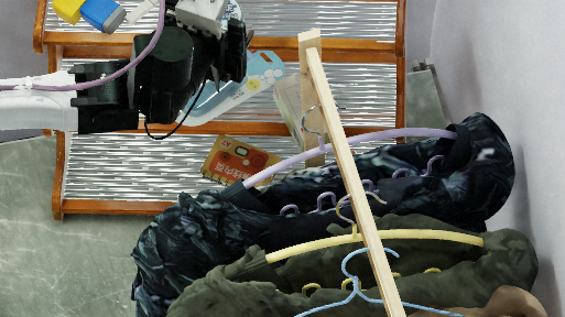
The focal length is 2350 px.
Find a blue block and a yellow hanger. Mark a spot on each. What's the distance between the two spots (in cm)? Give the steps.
Blue block: at (111, 17), depth ≈ 308.4 cm
Yellow hanger: at (324, 243), depth ≈ 267.1 cm
Difference in the image plane ≈ 40.2 cm
Depth difference = 308.4 - 267.1 = 41.3 cm
Distance = √(difference in the image plane² + depth difference²) = √(40.2² + 41.3²) = 57.6 cm
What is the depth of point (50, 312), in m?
3.176
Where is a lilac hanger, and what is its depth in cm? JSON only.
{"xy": [262, 174], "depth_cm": 274.0}
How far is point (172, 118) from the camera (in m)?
2.883
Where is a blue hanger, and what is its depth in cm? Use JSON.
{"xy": [347, 258], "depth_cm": 256.7}
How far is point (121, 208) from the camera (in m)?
3.249
